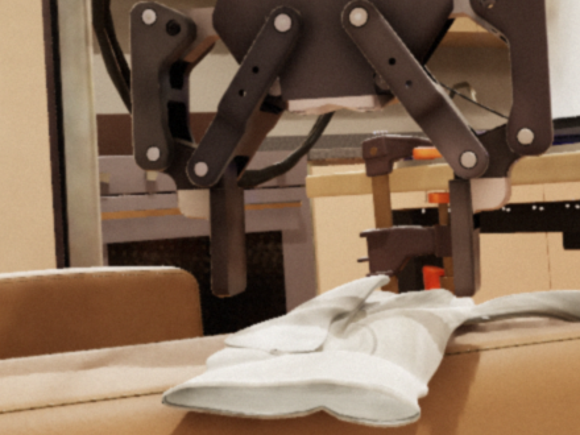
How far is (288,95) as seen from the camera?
1.021 feet

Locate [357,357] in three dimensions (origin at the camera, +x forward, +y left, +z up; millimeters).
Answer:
(253, -18, -38)

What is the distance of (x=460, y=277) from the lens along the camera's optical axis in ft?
0.975

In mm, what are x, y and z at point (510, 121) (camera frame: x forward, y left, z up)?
(288, -69, 30)

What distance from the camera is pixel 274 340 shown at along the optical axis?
29.5cm

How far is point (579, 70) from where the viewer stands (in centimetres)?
86.2

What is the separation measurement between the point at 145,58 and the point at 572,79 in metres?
0.633

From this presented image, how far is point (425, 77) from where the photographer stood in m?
0.291

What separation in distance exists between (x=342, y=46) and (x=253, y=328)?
3.89 inches

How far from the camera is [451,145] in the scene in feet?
0.963

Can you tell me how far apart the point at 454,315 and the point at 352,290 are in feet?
0.127

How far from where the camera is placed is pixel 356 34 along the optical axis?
0.971ft

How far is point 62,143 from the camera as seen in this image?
1.449 metres

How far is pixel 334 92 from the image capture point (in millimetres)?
306

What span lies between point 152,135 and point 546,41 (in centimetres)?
13.6

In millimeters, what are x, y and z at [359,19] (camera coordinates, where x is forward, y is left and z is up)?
(295, -22, 64)

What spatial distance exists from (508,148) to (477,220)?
0.032 meters
